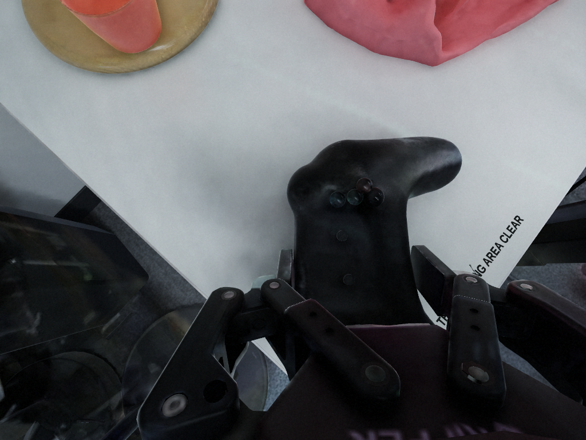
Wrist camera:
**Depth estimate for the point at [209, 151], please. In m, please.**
roughly 0.215 m

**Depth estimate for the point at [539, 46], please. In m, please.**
roughly 0.231 m

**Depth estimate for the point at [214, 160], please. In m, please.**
roughly 0.214 m

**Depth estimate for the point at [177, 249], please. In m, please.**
roughly 0.201 m

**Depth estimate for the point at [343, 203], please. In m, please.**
roughly 0.150 m

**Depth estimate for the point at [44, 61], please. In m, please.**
roughly 0.230 m

